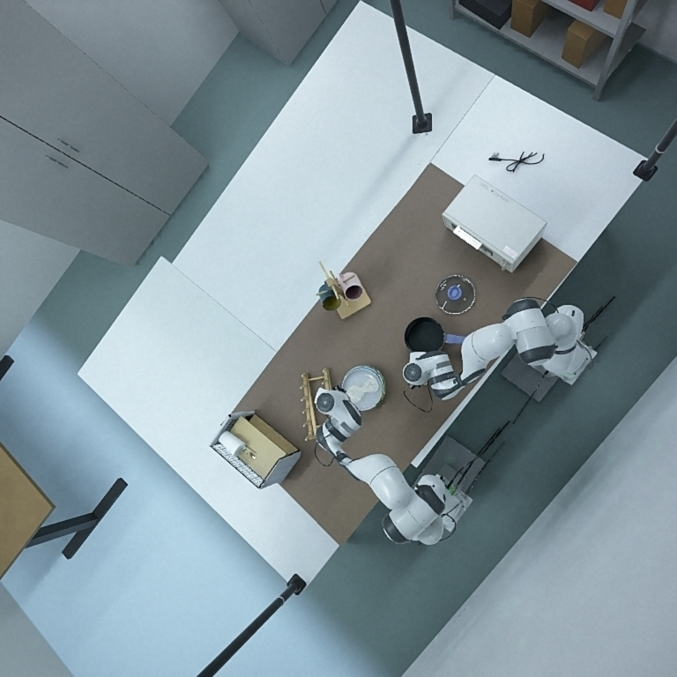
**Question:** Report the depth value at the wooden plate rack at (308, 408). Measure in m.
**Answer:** Around 2.37m.

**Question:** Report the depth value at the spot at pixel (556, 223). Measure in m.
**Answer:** Around 2.24m.

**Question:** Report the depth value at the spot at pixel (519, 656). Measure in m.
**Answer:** Around 1.74m.

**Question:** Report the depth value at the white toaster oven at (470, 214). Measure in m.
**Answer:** Around 2.14m.

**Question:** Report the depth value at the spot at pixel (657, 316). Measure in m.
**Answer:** Around 2.78m.

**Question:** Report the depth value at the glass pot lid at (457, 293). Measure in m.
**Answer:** Around 2.28m.

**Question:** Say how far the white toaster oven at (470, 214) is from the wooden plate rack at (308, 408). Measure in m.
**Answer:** Around 1.07m.

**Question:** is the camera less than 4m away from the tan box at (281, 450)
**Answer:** Yes.

